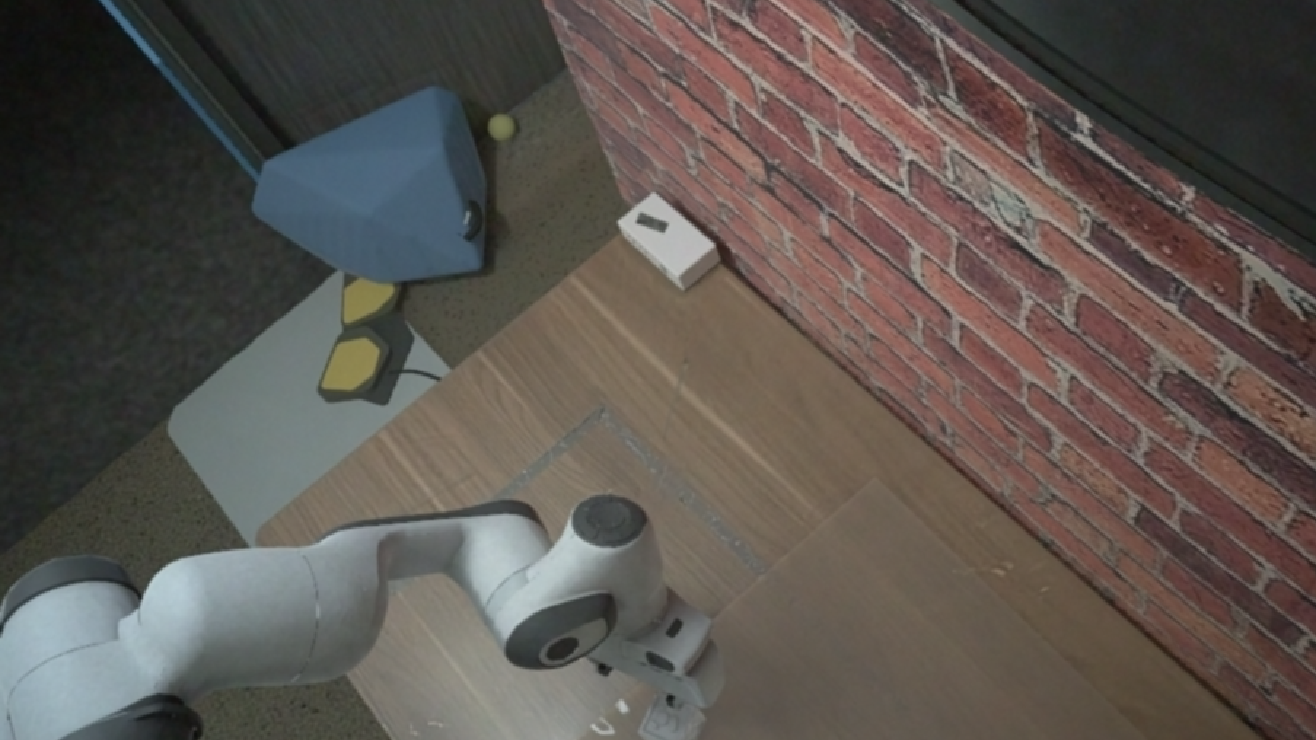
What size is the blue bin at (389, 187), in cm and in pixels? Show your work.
Physical span ≈ 45.8 cm
Edges: (284, 235), (482, 169)
Span in pixels = √((482 - 284)² + (235 - 169)²) = 209 px
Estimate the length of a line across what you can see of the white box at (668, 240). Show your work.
Physical span ≈ 8.2 cm
Edges: (650, 261), (689, 219)
Span in pixels = √((689 - 650)² + (261 - 219)²) = 57 px
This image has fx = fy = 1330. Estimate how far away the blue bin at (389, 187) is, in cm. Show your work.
Distance from the camera = focal length × physical span / span in pixels = 1330 × 45.8 / 209 = 291.5 cm
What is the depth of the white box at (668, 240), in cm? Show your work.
Distance from the camera = focal length × physical span / span in pixels = 1330 × 8.2 / 57 = 191.3 cm
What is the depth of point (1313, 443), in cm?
98.7
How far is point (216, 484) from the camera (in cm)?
289.0
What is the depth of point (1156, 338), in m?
1.071
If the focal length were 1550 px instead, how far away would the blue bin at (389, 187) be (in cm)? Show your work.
Distance from the camera = focal length × physical span / span in pixels = 1550 × 45.8 / 209 = 339.7 cm
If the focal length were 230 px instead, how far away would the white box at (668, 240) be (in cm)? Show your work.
Distance from the camera = focal length × physical span / span in pixels = 230 × 8.2 / 57 = 33.1 cm
